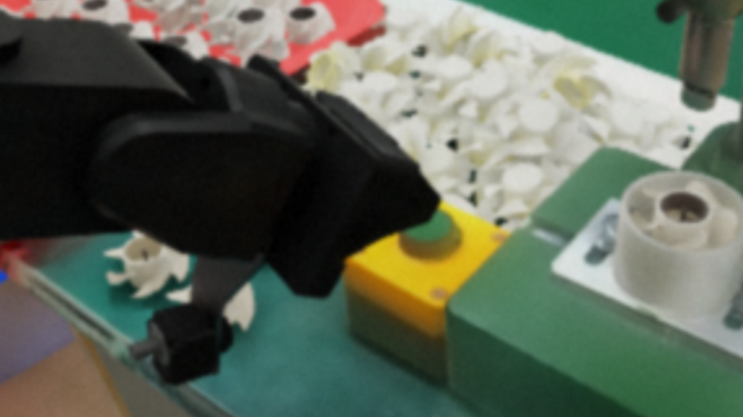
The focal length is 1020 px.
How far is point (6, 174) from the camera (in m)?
0.323
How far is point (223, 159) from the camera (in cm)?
35.9
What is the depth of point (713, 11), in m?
0.371
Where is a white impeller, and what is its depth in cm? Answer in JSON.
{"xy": [689, 236], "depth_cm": 44.0}
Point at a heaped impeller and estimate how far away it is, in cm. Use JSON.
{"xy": [537, 135], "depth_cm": 58.6}
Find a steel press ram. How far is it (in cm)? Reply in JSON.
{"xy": [702, 60], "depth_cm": 38.8}
